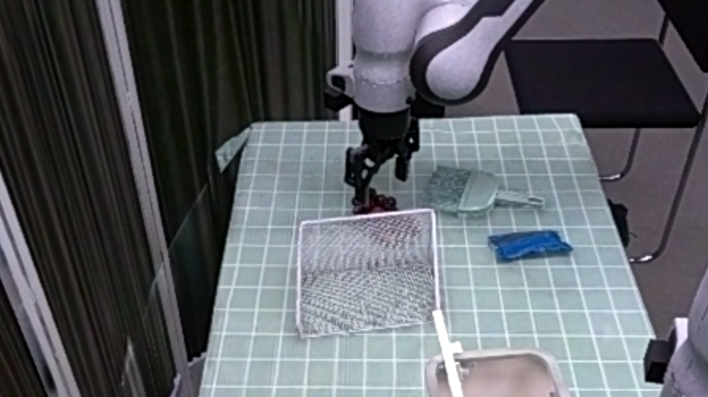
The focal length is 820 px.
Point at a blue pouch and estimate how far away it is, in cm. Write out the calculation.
Position in the image: (523, 244)
Edges: (495, 247), (562, 239)
Apparent size = sqrt((562 - 495)^2 + (247 - 239)^2) = 67 px
Physical size: about 10.0 cm
Depth = focal length * physical size / apparent size = 820 * 10.0 / 67 = 122.4 cm
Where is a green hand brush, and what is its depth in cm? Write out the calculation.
Position in the image: (472, 192)
Edges: (426, 188), (544, 199)
Apparent size = sqrt((544 - 426)^2 + (199 - 188)^2) = 119 px
Physical size: about 19.3 cm
Depth = focal length * physical size / apparent size = 820 * 19.3 / 119 = 133.0 cm
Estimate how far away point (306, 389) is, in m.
1.06
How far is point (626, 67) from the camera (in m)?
2.16
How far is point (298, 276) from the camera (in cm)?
111.8
